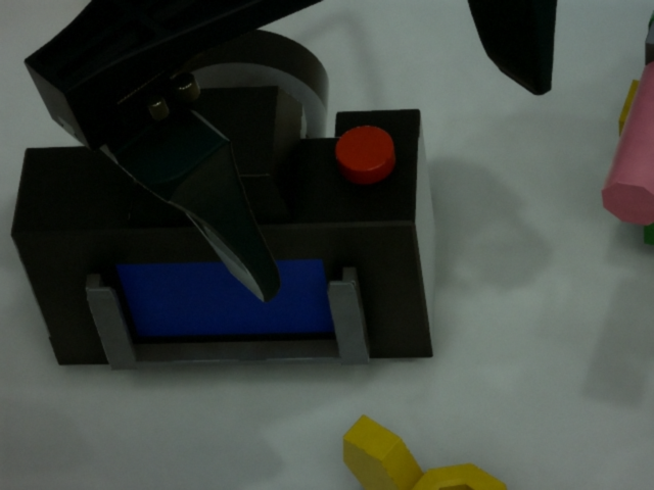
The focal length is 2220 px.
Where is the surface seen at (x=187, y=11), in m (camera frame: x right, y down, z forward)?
(-0.032, -0.054, 0.515)

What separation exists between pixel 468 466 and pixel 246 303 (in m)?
0.08

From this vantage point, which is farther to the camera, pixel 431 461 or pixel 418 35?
pixel 418 35

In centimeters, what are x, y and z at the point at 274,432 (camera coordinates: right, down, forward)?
(-1.5, 5.4, 64.1)

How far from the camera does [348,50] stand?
72.8 centimetres

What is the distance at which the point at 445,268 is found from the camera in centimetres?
67.0

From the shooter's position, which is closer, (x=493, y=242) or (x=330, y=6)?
(x=493, y=242)

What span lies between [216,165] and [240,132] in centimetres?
9.1

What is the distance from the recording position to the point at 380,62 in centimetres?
72.3

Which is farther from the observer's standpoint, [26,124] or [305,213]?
[26,124]

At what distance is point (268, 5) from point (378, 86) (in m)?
0.22

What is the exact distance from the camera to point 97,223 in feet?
2.00

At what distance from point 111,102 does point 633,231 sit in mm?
217

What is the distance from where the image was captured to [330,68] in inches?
28.51

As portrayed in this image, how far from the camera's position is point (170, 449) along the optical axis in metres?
0.64

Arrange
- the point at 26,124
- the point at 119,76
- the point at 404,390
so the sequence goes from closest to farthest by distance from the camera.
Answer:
the point at 119,76
the point at 404,390
the point at 26,124

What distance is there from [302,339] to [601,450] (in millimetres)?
92

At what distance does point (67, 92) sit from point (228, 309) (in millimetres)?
148

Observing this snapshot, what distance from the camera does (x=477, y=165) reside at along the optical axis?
2.272ft

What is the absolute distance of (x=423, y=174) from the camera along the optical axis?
0.63m

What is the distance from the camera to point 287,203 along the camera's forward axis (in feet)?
1.97

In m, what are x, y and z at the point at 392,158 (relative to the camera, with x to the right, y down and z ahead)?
(0.018, -0.024, 0.607)

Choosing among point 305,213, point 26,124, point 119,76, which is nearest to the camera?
point 119,76
